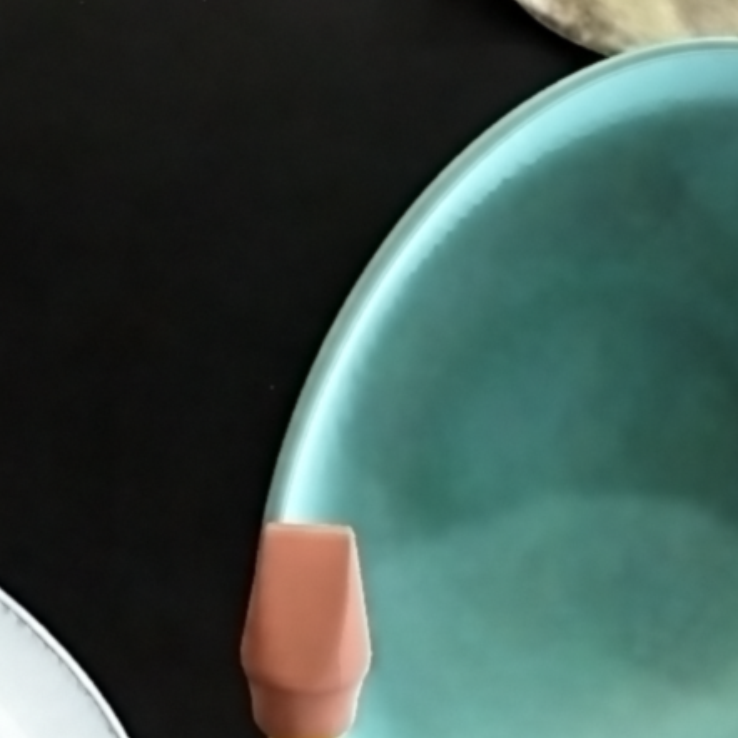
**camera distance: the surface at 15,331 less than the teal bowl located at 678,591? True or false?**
True.

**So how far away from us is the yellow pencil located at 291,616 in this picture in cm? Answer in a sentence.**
It's 6.4 centimeters away.

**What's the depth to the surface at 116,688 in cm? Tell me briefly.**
Approximately 15.4 centimeters.

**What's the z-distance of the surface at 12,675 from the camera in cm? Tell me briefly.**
Roughly 14.4 centimeters from the viewpoint.

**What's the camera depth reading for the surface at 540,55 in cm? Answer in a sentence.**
It's roughly 15.3 centimeters from the lens.

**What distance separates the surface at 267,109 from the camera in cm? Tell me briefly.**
Estimated at 14.6 centimeters.

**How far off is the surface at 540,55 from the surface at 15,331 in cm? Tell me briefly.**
Somewhere around 13.8 centimeters.

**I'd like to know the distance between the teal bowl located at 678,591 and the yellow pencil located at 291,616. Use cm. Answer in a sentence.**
That's roughly 14.6 centimeters.

